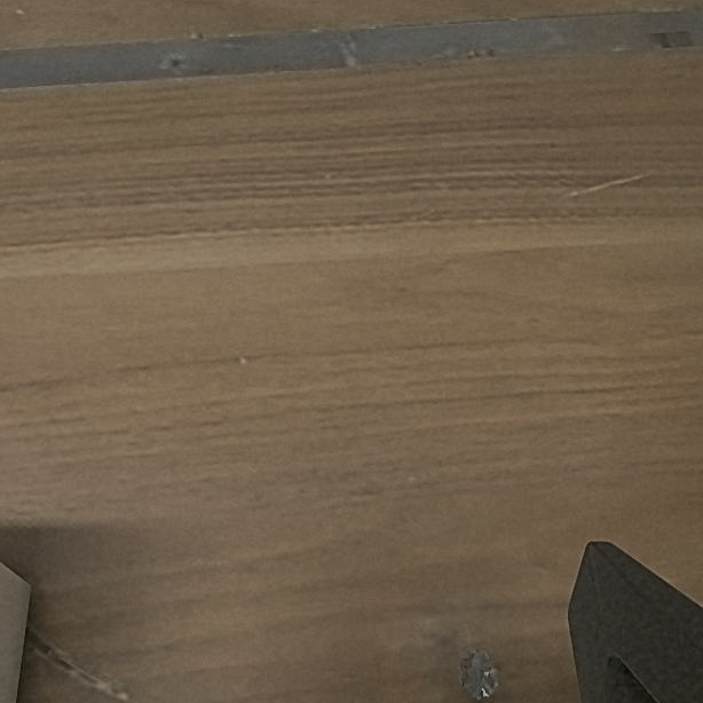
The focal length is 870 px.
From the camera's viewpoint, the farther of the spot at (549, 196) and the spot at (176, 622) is the spot at (549, 196).
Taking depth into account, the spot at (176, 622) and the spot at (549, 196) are 7.1 in apart.
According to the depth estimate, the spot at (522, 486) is 9.7 in from the camera.
